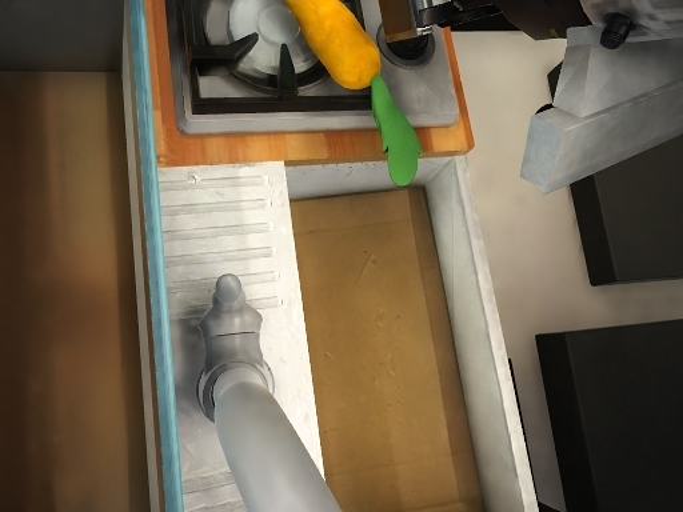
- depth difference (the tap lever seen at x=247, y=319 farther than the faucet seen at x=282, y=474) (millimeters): 153
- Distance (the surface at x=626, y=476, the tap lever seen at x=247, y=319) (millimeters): 920
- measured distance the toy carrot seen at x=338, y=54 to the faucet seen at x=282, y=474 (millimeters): 274
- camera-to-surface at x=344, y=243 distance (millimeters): 448
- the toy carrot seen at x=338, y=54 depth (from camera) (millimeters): 314
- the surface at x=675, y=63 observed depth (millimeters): 230
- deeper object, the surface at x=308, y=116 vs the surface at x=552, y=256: surface at x=552, y=256
